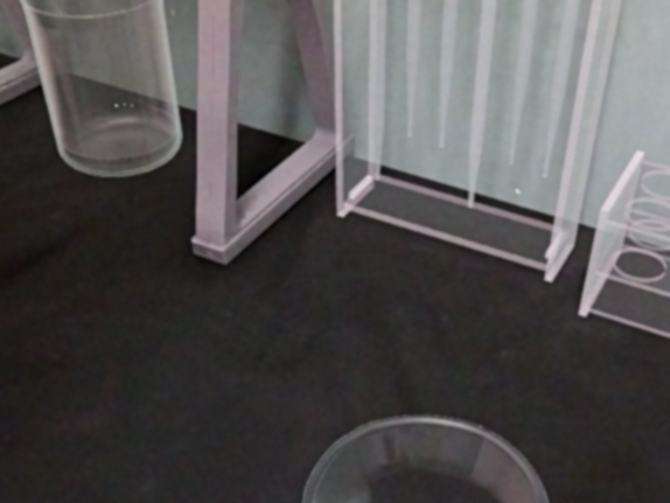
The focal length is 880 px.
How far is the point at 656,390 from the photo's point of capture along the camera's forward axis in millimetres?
460

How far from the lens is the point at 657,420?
0.442 meters

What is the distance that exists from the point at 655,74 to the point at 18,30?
511 millimetres

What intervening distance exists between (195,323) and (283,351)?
57 millimetres

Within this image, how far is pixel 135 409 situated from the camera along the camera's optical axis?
45.7cm

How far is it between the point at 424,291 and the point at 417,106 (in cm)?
15.3

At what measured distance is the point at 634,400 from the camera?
454mm

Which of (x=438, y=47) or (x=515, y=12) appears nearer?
(x=515, y=12)

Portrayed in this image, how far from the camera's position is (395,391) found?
464 mm

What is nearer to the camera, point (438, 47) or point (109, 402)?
point (109, 402)

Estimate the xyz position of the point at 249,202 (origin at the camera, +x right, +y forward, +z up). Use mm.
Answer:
(-56, 587, 31)

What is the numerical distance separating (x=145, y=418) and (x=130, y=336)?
0.067m

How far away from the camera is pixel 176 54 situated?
28.23 inches

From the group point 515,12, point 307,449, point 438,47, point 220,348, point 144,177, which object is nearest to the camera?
point 307,449

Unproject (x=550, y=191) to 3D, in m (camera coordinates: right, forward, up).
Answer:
(0.148, 0.599, 0.041)

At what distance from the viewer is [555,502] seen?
40.0cm

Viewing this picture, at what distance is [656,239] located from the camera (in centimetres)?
57.3
